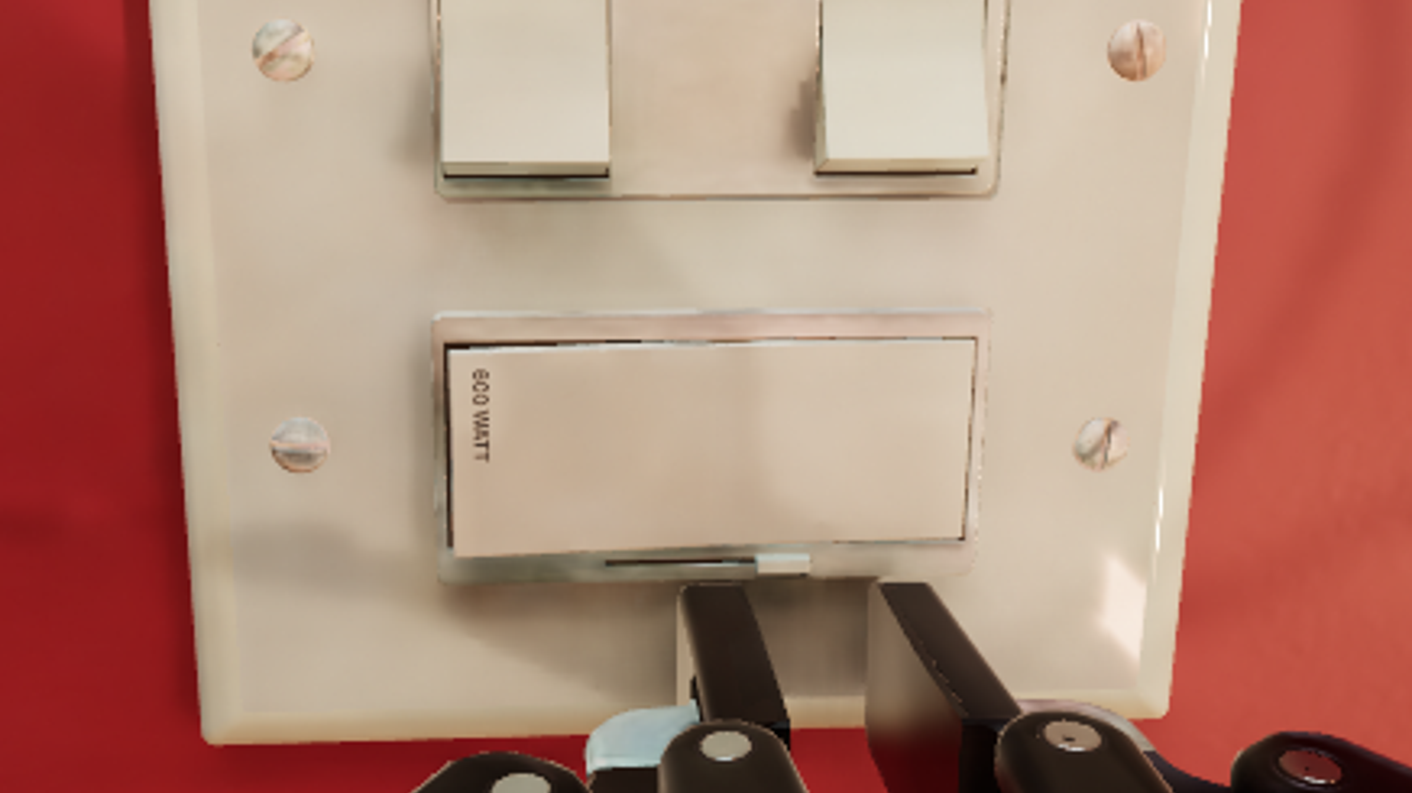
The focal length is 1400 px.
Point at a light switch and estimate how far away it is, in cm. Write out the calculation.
Pixel: (506, 17)
Edge pixels: (440, 45), (608, 45)
Apparent size = 608 - 440 = 168 px
True size ≈ 1.8 cm
Distance from the camera = focal length * true size / apparent size = 1400 * 1.8 / 168 = 15.0 cm
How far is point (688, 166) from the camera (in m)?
0.158
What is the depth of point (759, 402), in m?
0.162
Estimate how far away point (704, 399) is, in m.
0.162
